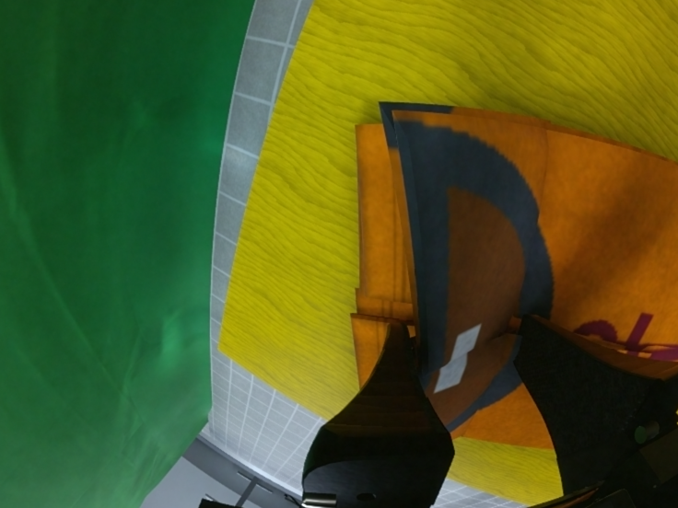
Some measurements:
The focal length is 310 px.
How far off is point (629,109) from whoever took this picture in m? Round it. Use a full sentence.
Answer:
Along the camera's viewing axis, point (629,109) is 0.07 meters out.
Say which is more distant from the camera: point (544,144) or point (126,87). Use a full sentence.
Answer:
Between point (126,87) and point (544,144), the one that lies farther from the camera is point (126,87).
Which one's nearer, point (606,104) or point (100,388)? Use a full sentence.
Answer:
Out of point (606,104) and point (100,388), closest to the camera is point (606,104).
